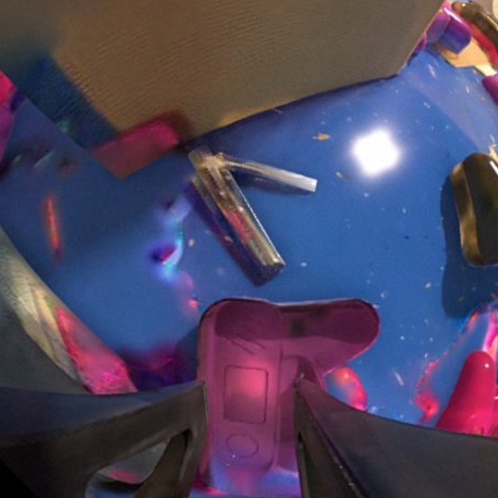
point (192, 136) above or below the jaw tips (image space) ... above
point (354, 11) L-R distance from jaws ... 46 millimeters right
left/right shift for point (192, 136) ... 43 millimeters left
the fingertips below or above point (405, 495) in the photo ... above
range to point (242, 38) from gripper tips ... 135 millimeters
